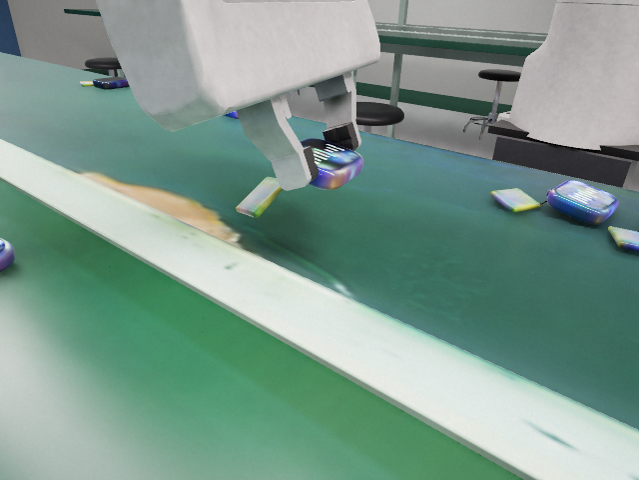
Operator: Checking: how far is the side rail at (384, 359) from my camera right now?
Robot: 7.7in.
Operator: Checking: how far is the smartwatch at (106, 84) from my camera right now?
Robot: 28.3in.
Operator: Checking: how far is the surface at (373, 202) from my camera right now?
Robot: 14.0in.
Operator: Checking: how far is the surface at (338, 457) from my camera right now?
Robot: 6.2in.
